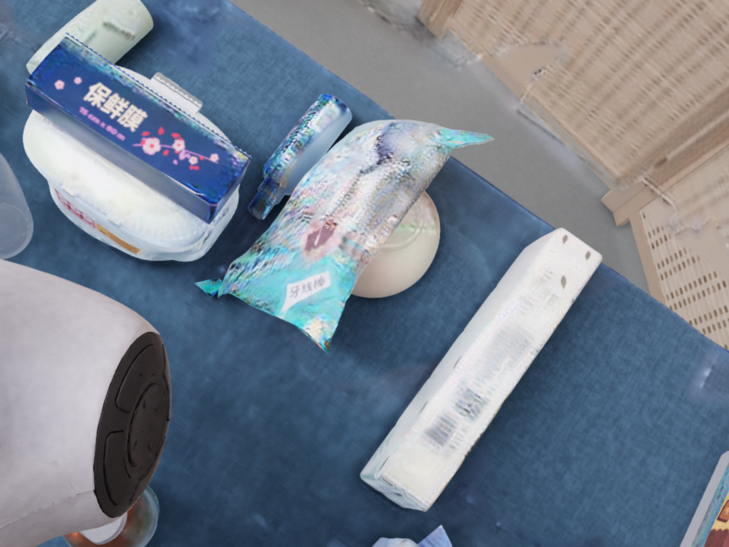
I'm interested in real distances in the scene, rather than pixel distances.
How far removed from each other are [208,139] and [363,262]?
0.487 feet

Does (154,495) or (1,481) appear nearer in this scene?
(1,481)

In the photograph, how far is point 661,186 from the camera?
160.6 cm

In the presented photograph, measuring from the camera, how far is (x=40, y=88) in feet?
2.11

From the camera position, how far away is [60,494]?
30.7cm

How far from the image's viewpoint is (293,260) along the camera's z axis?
27.84 inches

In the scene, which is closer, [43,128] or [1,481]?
[1,481]

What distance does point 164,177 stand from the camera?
0.65m

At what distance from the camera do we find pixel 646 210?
5.467 feet

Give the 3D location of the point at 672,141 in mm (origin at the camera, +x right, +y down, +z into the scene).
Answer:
(513, -220, 1525)

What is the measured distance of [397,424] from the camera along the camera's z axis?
78.1 centimetres

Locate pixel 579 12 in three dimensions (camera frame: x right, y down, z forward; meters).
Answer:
(0.347, -0.421, 1.478)

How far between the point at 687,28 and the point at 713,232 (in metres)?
0.34

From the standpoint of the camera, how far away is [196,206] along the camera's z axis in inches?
26.18

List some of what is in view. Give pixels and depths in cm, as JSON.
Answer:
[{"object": "dark blue box", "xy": [127, 127], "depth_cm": 64.9}, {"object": "white long box", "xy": [511, 308], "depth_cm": 76.2}]

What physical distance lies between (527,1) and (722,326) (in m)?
0.63

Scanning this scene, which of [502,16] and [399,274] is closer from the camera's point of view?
[399,274]

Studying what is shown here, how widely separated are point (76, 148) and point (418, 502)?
372mm
